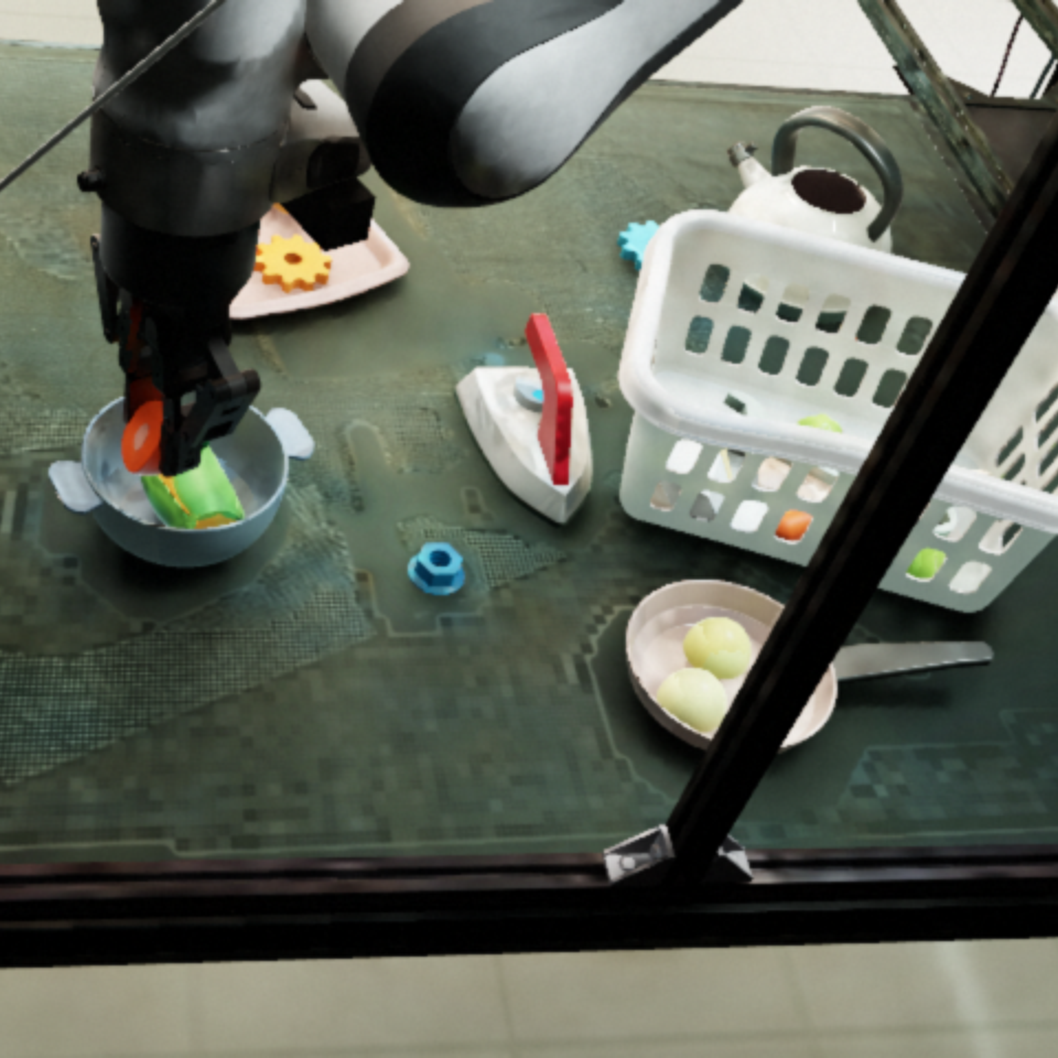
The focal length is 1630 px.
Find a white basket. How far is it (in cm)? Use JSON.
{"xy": [671, 292], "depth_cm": 103.7}
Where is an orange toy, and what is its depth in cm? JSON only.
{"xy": [146, 459], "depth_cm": 85.2}
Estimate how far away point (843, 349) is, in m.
1.037
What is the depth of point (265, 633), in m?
0.891
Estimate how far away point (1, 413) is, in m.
0.981
